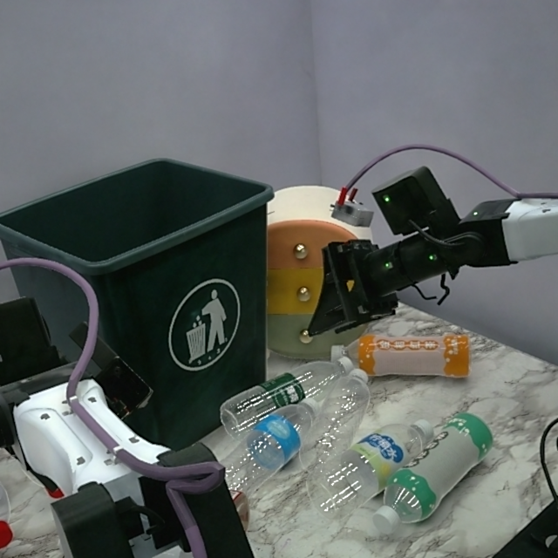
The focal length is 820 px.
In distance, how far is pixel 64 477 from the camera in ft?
1.69

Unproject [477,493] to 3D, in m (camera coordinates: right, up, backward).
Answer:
(0.257, -0.279, -1.059)

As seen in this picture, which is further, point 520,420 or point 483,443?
point 520,420

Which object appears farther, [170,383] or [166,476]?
[170,383]

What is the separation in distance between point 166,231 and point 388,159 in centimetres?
44.2

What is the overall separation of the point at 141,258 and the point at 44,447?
44.8 centimetres

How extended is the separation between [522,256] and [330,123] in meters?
0.76

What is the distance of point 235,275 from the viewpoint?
1.13 meters

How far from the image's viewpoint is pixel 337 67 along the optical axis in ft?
4.93

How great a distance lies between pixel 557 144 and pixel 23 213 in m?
0.79

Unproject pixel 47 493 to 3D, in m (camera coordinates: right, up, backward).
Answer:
(-0.319, -0.295, -1.123)

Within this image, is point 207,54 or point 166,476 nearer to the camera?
point 166,476

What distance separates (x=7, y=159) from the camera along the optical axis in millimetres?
1204

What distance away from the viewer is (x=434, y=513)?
3.391 ft

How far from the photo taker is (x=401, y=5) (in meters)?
1.35

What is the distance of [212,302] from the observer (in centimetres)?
110.7

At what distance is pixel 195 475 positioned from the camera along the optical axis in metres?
0.42

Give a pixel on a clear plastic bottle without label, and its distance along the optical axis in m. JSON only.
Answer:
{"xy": [345, 398], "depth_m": 1.165}
